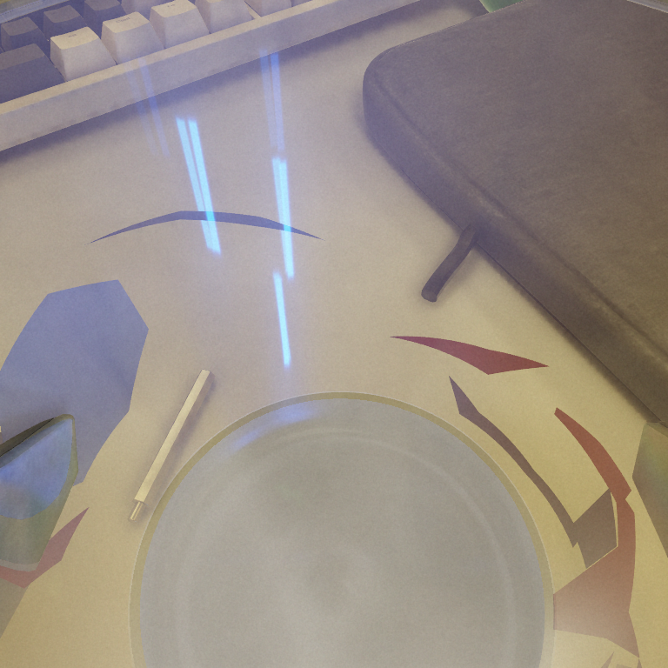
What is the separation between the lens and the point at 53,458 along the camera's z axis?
0.222ft

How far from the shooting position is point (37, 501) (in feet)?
0.212

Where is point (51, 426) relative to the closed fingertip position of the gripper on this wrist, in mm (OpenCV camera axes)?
(-36, -2, -7)

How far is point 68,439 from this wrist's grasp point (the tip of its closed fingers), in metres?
0.035

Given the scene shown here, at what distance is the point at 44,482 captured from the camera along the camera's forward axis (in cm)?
6.6

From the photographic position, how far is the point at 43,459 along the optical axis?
0.065 m

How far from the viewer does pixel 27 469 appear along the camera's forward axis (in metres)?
0.062

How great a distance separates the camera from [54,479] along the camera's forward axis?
6.9cm

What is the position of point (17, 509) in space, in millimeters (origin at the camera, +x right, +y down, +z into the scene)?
(-34, 19, 60)

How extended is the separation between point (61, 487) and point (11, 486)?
1.2 centimetres

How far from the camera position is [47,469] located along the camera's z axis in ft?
0.218

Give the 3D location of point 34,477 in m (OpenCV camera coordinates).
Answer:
(-0.034, 0.016, 0.063)

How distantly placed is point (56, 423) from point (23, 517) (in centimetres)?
1.2

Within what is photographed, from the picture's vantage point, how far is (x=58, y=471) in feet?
0.228

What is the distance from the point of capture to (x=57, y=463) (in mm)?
69

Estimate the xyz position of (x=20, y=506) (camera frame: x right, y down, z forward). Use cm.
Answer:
(-3.4, 1.9, 6.1)
